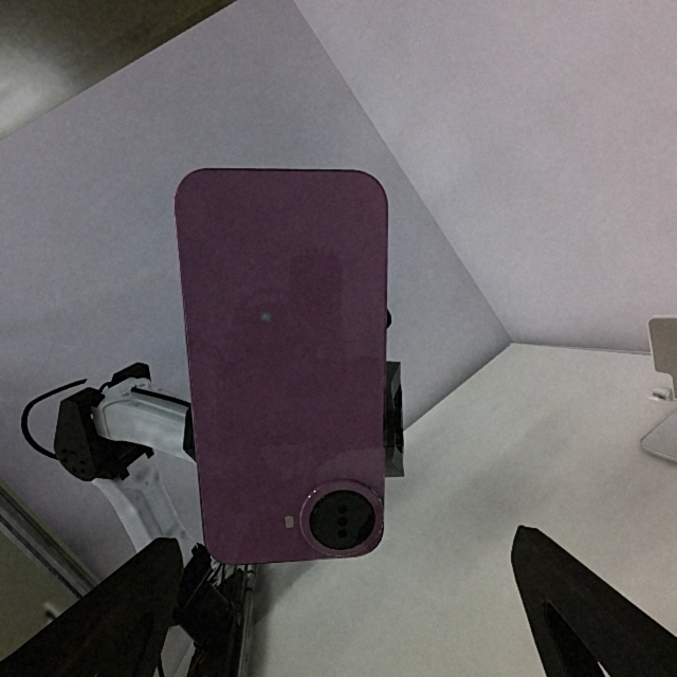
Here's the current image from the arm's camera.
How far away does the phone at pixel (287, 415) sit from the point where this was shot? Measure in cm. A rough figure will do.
12 centimeters.
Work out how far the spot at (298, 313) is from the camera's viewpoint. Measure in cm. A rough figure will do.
11 centimeters.
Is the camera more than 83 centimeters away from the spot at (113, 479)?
No.
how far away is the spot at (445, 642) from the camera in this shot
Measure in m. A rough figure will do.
0.33 meters.
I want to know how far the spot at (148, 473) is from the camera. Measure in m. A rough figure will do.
0.43 meters.
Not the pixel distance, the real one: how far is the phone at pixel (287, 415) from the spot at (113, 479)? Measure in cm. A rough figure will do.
40 centimeters.
